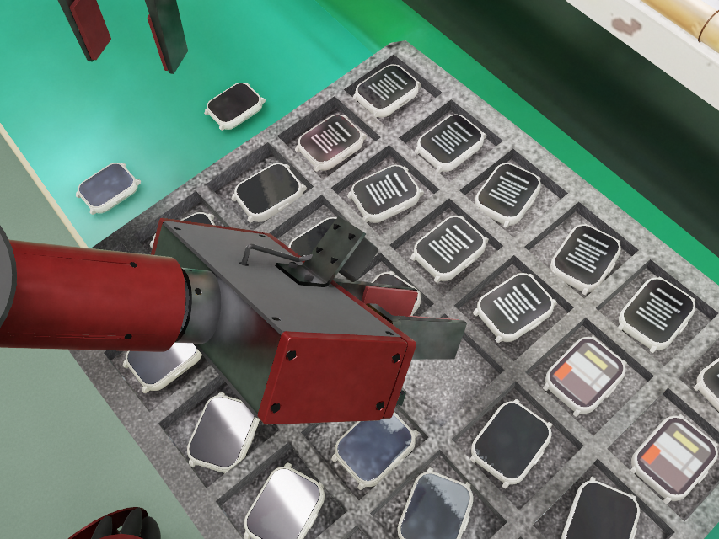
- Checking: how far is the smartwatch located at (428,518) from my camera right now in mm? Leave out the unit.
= 472
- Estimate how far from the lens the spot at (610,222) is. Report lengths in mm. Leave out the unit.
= 563
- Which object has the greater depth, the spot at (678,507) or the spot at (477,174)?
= spot at (477,174)
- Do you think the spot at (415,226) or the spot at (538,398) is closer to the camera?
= spot at (538,398)
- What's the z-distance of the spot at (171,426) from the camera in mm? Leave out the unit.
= 531
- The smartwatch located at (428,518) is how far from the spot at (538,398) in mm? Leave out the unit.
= 105
